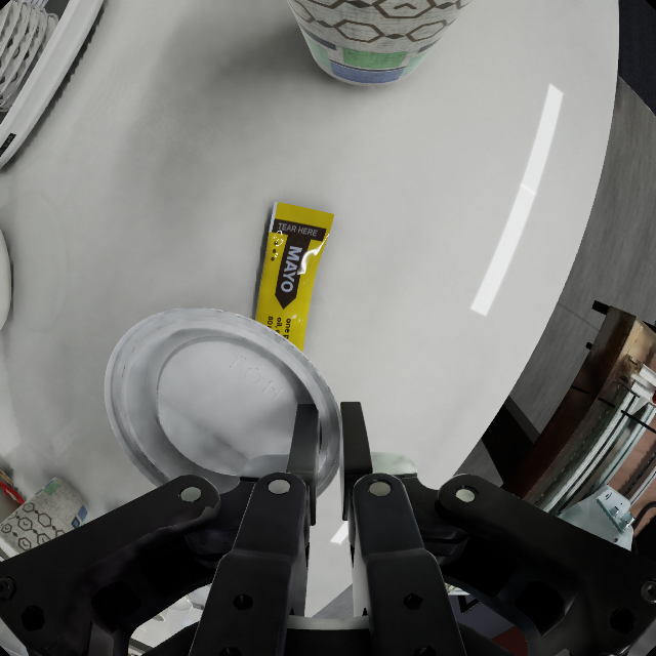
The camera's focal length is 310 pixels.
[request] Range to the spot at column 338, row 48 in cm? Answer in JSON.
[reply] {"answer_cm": 9.0}
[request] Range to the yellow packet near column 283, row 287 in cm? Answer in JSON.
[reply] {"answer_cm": 15.4}
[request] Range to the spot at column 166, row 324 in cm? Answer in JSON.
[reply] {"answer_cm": 9.2}
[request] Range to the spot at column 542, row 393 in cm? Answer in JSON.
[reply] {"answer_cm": 111.3}
